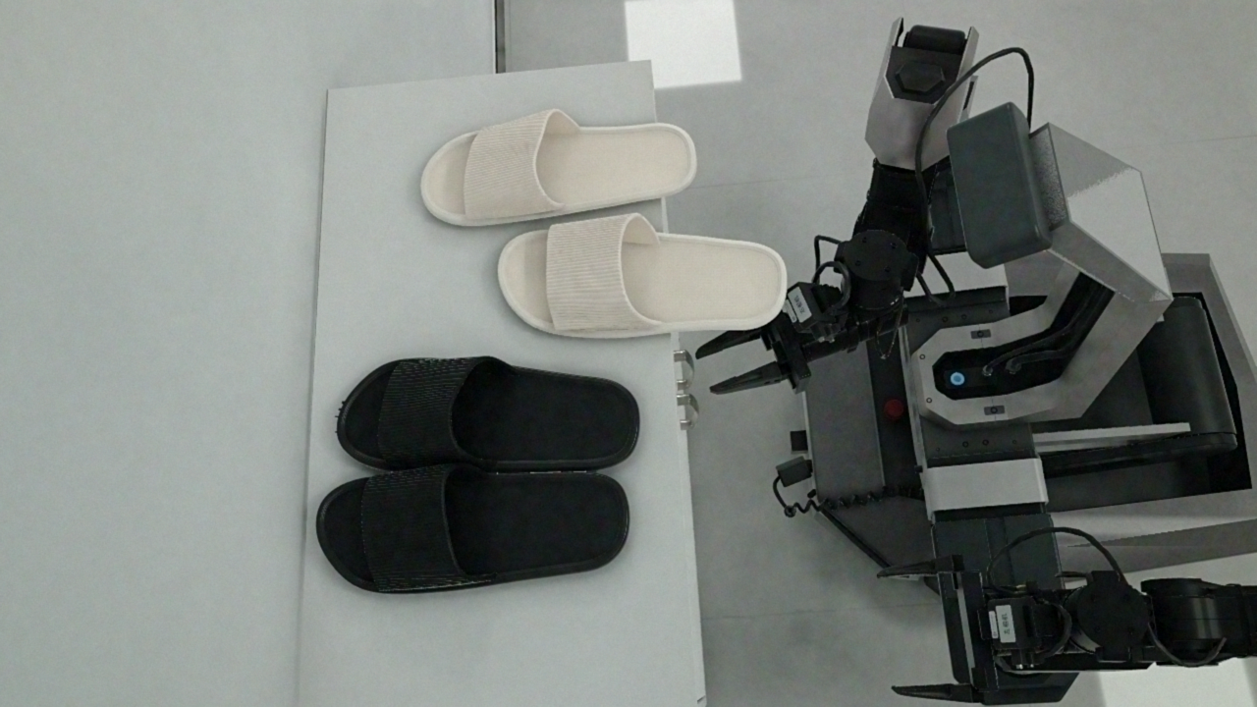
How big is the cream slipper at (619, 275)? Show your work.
Actual size ≈ 24.9 cm
Opposite edges: (499, 283), (784, 265)
Size in the image = √((784 - 499)² + (283 - 265)²) = 286 px
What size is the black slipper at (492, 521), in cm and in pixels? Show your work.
Actual size ≈ 25.3 cm
Opposite edges: (320, 546), (628, 502)
Size in the image = √((628 - 320)² + (546 - 502)²) = 311 px
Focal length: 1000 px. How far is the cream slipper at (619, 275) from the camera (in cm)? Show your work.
Distance from the camera = focal length · actual size / size in the image = 1000 · 24.9 / 286 = 87.1 cm
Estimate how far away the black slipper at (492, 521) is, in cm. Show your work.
Distance from the camera = focal length · actual size / size in the image = 1000 · 25.3 / 311 = 81.4 cm
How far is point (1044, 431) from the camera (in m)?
1.569
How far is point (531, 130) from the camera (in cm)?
88.6
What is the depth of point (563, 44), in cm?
204.1
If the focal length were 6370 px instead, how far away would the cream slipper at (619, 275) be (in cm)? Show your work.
Distance from the camera = focal length · actual size / size in the image = 6370 · 24.9 / 286 = 554.6 cm
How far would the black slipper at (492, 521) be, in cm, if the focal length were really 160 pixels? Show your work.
Distance from the camera = focal length · actual size / size in the image = 160 · 25.3 / 311 = 13.0 cm
